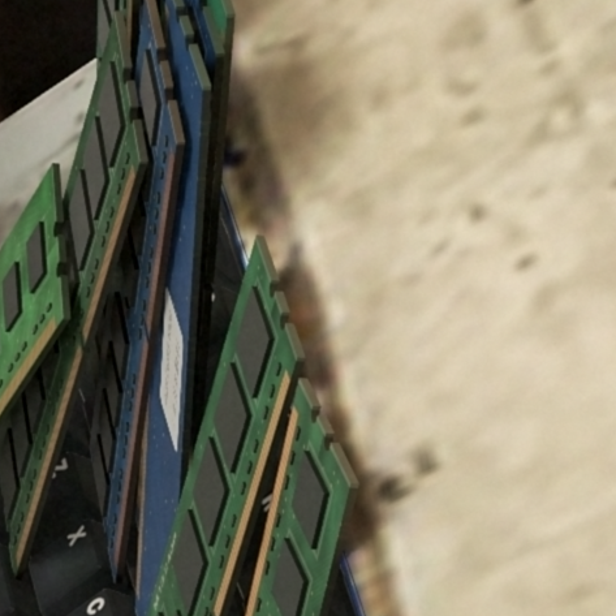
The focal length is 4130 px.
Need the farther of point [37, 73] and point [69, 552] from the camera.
point [37, 73]
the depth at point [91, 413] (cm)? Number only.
77.4
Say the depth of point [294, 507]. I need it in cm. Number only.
60.4
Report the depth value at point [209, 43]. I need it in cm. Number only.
63.7
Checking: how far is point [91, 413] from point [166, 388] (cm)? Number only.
9.5
